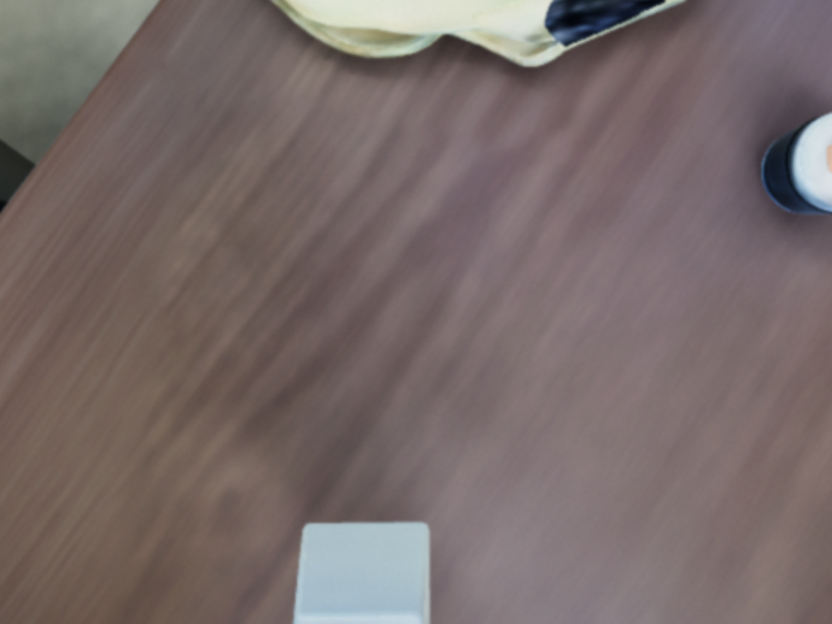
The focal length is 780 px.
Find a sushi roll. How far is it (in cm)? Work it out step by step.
Pixel: (802, 164)
Edges: (829, 114), (829, 213)
Span in the image = 213 − 114 = 99 px
Actual span ≈ 3.1 cm
Depth = focal length × actual span / span in the image = 780 × 3.1 / 99 = 24.4 cm
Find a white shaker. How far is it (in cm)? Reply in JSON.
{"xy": [356, 578], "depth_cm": 18.9}
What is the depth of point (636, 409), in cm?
26.2
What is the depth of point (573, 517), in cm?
26.0
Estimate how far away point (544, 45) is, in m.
0.262
